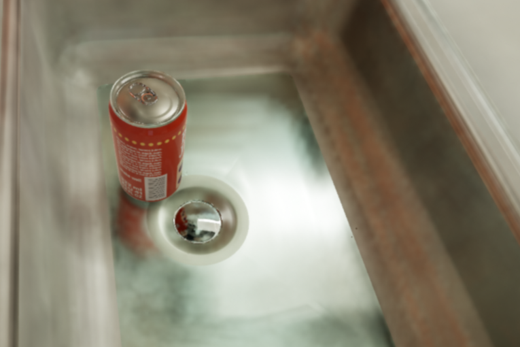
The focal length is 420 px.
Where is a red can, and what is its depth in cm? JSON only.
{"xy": [156, 122], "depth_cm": 28.7}
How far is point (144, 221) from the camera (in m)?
0.37
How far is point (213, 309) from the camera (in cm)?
33.4
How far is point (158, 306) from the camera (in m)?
0.33
